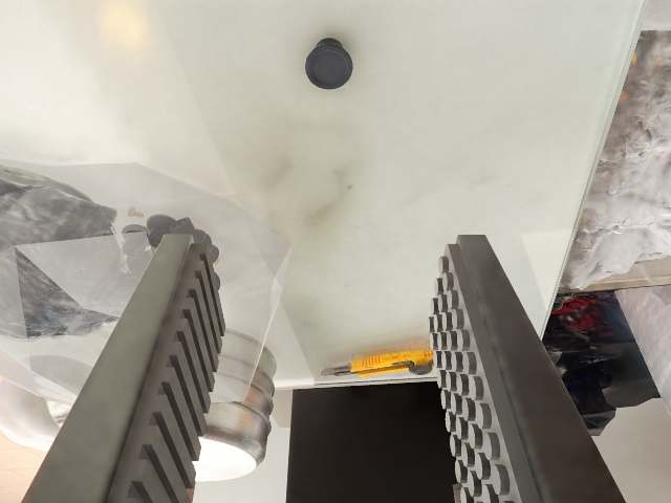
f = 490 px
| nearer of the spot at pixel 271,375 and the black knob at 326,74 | The black knob at 326,74 |
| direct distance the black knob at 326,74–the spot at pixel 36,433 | 455 mm |
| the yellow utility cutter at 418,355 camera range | 482 mm |
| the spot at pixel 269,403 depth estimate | 492 mm |
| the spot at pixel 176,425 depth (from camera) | 65 mm |
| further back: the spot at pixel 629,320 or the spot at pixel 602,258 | The spot at pixel 629,320 |
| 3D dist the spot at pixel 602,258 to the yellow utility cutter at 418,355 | 192 mm |
